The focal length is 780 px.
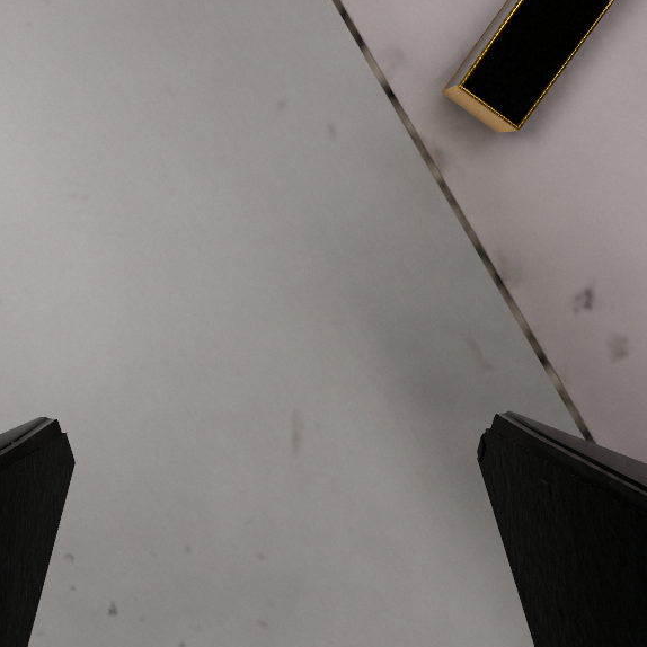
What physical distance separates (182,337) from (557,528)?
0.175 metres

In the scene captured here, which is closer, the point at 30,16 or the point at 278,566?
the point at 30,16

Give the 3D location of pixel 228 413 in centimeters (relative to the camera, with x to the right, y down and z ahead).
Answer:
(-3.3, 3.0, 26.4)

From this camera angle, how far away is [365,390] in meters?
0.265

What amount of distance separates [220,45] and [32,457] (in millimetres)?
168

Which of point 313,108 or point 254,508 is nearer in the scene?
point 313,108

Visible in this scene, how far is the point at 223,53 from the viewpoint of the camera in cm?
23.8

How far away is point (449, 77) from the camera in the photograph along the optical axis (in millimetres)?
243

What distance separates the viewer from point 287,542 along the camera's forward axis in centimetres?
27.6

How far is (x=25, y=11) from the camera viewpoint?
0.232 meters

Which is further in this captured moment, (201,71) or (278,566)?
(278,566)

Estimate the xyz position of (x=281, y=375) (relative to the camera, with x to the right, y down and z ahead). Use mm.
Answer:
(-15, 17, 262)

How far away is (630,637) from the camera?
84 millimetres

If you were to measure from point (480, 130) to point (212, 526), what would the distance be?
0.160 m

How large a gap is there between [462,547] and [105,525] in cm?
12.4

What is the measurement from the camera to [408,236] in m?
0.255

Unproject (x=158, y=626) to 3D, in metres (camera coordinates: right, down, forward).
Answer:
(-0.059, 0.106, 0.280)

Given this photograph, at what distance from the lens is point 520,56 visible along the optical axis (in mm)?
222

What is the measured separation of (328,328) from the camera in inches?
10.23

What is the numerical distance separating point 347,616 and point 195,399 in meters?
0.094

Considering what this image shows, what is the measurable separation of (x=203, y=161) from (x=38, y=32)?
6.5 cm
